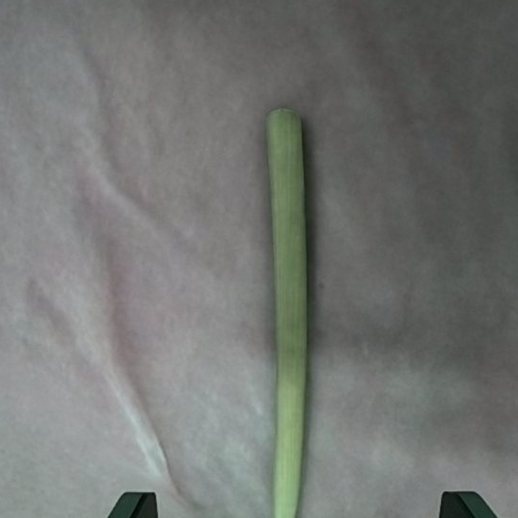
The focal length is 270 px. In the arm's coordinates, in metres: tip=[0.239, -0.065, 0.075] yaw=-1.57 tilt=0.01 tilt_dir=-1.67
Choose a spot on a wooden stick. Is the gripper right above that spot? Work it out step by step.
Wooden stick: pixel (289, 279)
Spot straight below the gripper: (287, 383)
Gap right in the picture ~ 0.000 m
Gap up in the picture ~ 0.052 m
Picture right, in the arm's axes = (cos(yaw), sin(yaw)) = (cos(-1.57), sin(-1.57)) = (0.001, -1.000)
Picture up, in the arm's axes = (-sin(yaw), cos(yaw)) = (1.000, 0.001)
Move = gap right * picture right + gap up * picture up = 0.000 * (0.001, -1.000) + 0.052 * (1.000, 0.001) = (0.052, 0.000) m
Target = tip + move = (0.239, -0.065) + (0.052, 0.000) = (0.291, -0.065) m
Distance to move = sqrt(0.052**2 + 0.000**2) = 0.052 m
Lined up (within 0.02 m)? 0.052 >= 0.02, so no
